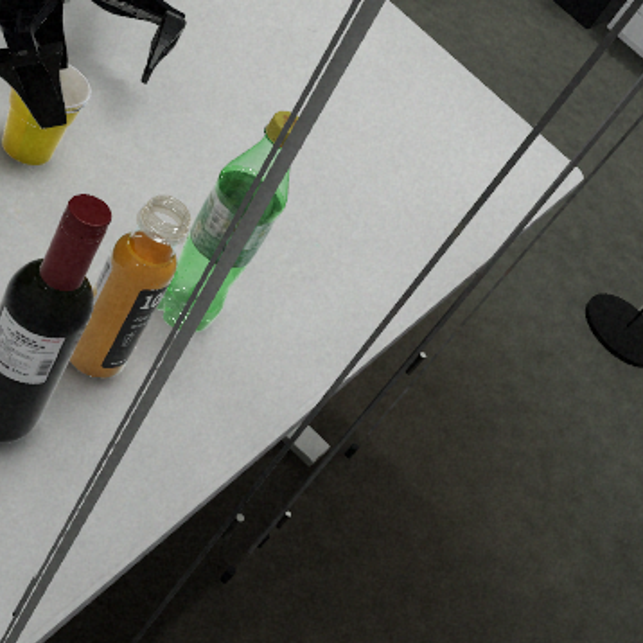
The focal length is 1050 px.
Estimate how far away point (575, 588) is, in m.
2.109
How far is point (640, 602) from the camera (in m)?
2.174
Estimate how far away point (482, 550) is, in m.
2.049
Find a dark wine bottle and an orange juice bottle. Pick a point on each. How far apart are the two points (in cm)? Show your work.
Dark wine bottle: pixel (42, 343), depth ≈ 73.3 cm
Orange juice bottle: pixel (121, 315), depth ≈ 84.5 cm
Offset across the image ≈ 3.5 cm
Depth offset = 84.5 − 73.3 = 11.2 cm
Distance = √(offset across the image² + depth offset²) = √(3.5² + 11.2²) = 11.7 cm
